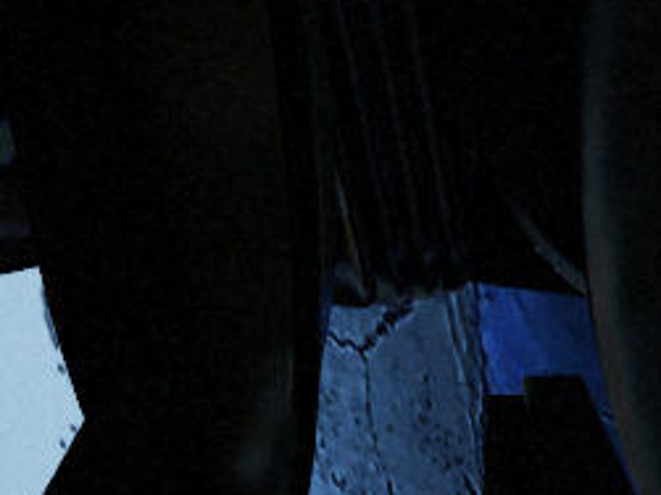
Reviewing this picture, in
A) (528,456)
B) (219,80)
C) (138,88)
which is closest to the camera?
(528,456)

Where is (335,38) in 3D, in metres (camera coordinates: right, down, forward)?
(0.001, -0.054, 0.351)

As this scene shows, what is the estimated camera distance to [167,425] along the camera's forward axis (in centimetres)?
10.3

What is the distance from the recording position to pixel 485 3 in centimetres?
30.8

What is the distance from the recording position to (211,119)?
0.704 feet

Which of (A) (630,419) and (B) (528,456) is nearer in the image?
(B) (528,456)

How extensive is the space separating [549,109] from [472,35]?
0.025m

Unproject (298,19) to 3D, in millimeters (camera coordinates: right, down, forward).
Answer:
(-4, -27, 158)

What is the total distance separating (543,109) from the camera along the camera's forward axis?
0.305 meters

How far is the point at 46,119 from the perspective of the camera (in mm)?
249

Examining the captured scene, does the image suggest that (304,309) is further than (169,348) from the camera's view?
No

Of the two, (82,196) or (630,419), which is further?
(82,196)

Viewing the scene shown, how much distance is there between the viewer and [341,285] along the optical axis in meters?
0.351

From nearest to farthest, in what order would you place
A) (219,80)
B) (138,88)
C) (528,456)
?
(528,456) → (219,80) → (138,88)

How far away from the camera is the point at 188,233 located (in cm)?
23.3

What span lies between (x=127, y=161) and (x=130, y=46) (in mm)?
21

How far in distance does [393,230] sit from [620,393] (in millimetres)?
162

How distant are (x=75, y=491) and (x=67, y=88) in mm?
161

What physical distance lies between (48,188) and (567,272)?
118 mm

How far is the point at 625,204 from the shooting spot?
0.168 m

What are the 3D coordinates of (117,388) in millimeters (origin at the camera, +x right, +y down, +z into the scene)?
(-17, 11, 107)

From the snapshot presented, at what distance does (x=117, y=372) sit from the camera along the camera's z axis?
24.9cm

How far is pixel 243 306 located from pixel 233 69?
0.040 meters
